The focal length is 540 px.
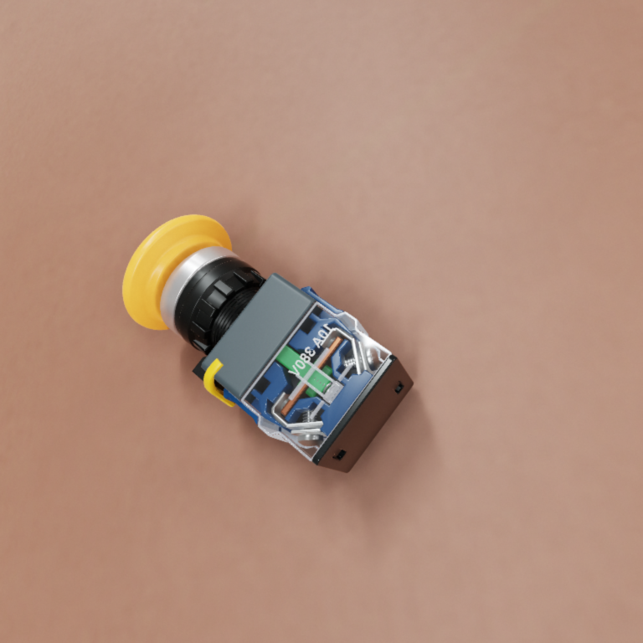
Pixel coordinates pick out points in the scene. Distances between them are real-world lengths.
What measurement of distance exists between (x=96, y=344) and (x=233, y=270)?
3.04 inches

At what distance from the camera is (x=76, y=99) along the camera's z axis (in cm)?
25.8

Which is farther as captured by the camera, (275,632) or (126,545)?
(126,545)

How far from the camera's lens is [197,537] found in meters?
0.15

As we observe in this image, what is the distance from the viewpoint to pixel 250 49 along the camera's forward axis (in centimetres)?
22.8

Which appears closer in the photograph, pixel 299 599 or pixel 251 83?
pixel 299 599

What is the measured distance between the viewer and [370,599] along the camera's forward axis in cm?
13.4

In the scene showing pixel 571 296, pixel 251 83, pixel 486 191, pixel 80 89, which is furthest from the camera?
pixel 80 89

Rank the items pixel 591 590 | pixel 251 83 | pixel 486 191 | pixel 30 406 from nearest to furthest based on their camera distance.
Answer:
pixel 591 590, pixel 486 191, pixel 30 406, pixel 251 83

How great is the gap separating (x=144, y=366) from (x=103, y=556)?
60 millimetres

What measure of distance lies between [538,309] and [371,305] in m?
0.05

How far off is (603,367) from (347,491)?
0.07 metres

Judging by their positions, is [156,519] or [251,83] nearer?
[156,519]

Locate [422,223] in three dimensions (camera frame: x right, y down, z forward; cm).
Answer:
(3.2, -3.1, 16.9)

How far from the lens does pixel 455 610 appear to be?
0.13 m

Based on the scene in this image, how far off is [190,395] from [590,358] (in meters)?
0.12

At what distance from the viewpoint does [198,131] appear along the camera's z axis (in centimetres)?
22.0

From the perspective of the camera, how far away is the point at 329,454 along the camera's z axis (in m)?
0.12

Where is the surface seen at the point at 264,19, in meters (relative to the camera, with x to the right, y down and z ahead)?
(-0.024, -0.130, 0.233)

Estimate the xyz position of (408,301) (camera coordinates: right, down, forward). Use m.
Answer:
(0.026, -0.006, 0.160)

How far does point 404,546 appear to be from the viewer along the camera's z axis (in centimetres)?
13.6

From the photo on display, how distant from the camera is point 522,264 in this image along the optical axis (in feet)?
0.50

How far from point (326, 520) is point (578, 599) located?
6.2 centimetres
